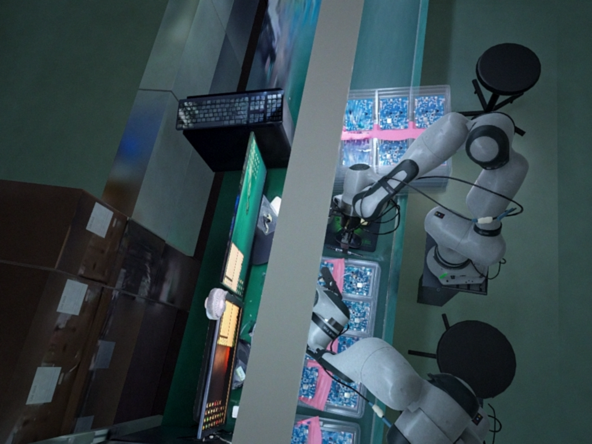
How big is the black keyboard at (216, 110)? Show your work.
Real size ≈ 42.8 cm
Edge pixels: (176, 114), (283, 106)
Size in pixels = √((283 - 176)² + (114 - 106)²) = 107 px
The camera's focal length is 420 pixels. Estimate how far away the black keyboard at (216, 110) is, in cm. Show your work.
Depth = focal length · real size / size in pixels = 420 · 42.8 / 107 = 168.0 cm
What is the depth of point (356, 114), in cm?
170.0
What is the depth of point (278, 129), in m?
1.606
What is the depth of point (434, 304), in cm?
227.5
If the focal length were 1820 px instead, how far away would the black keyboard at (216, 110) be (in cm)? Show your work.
Depth = focal length · real size / size in pixels = 1820 · 42.8 / 107 = 728.0 cm
